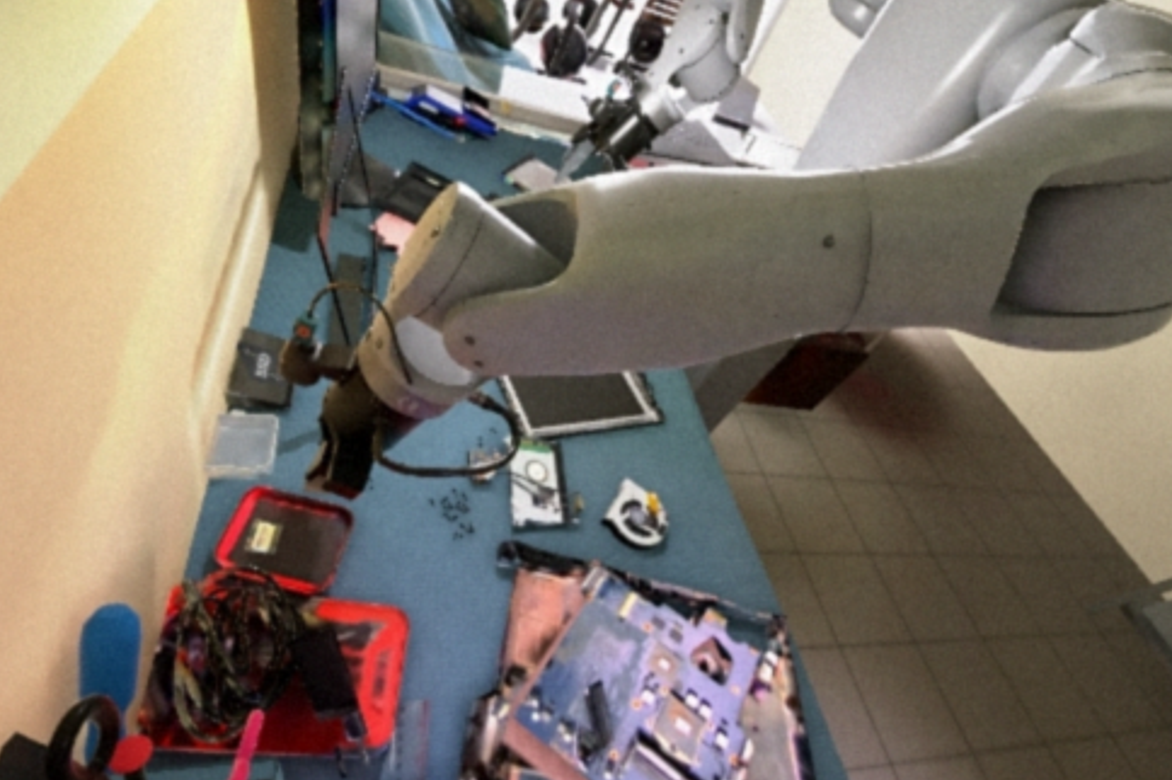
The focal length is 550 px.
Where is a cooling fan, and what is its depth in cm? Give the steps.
Pixel: (645, 522)
Opposite edges: (612, 504), (664, 535)
Size in pixels = √((664 − 612)² + (535 − 504)²) = 61 px
True size ≈ 6.8 cm
Depth = focal length × true size ÷ size in pixels = 550 × 6.8 ÷ 61 = 61.3 cm
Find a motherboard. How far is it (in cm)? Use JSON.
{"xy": [611, 710], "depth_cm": 47.2}
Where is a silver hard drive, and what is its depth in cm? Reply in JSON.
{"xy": [543, 466], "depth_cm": 62.6}
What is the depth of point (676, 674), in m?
0.510
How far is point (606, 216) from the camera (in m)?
0.278
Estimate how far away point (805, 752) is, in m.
0.517
